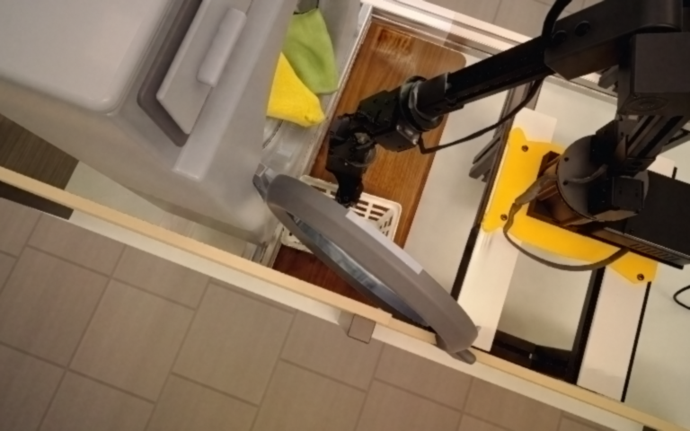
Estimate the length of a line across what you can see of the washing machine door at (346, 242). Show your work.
Physical size ≈ 22.3 cm
Endpoints: (267, 180), (472, 343)
Size in the image = √((472 − 267)² + (343 − 180)²) = 262 px
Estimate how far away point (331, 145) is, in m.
0.486
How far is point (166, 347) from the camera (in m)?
1.460
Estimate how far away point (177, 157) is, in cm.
29.1
